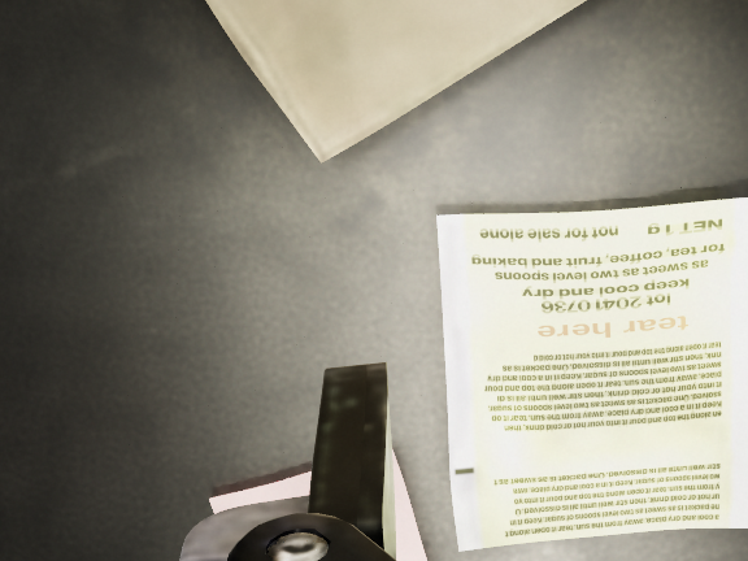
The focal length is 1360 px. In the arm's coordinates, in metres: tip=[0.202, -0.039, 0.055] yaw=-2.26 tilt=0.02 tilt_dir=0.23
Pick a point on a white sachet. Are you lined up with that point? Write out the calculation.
White sachet: at (595, 339)
Where the gripper would land: (604, 222)
Offset right in the picture ≈ -0.002 m
Offset up in the picture ≈ -0.021 m
Picture right, in the arm's axes = (cos(yaw), sin(yaw)) = (cos(-2.26), sin(-2.26)) = (-0.636, -0.772)
Picture up, in the arm's axes = (-sin(yaw), cos(yaw)) = (0.772, -0.636)
Move = offset right · picture right + offset up · picture up = -0.002 · (-0.636, -0.772) + (-0.021) · (0.772, -0.636) = (-0.015, 0.015) m
Target = tip + move = (0.202, -0.039) + (-0.015, 0.015) = (0.187, -0.024) m
Distance to move = √((-0.015)² + 0.015²) = 0.021 m
Lined up (within 0.02 m)? 0.021 ≥ 0.02, so no
